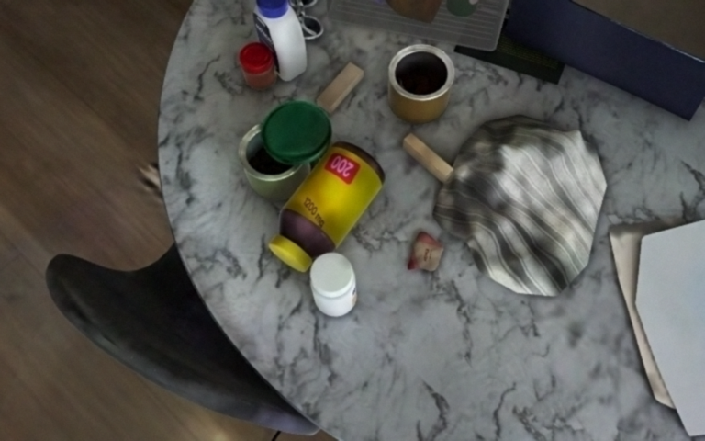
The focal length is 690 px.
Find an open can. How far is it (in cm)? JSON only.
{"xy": [412, 98], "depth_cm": 87.2}
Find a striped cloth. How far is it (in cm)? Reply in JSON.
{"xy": [531, 237], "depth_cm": 84.4}
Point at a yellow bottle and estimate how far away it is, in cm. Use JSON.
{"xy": [318, 230], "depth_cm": 79.4}
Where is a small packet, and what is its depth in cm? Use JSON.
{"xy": [427, 252], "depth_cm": 85.0}
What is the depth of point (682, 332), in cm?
80.0
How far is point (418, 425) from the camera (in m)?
0.779
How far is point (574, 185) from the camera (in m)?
0.858
